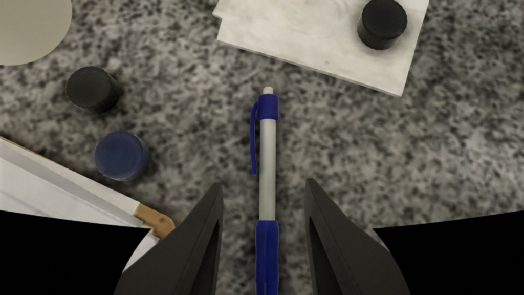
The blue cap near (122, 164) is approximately 1.1 in in width.
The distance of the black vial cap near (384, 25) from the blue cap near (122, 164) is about 6.4 in.
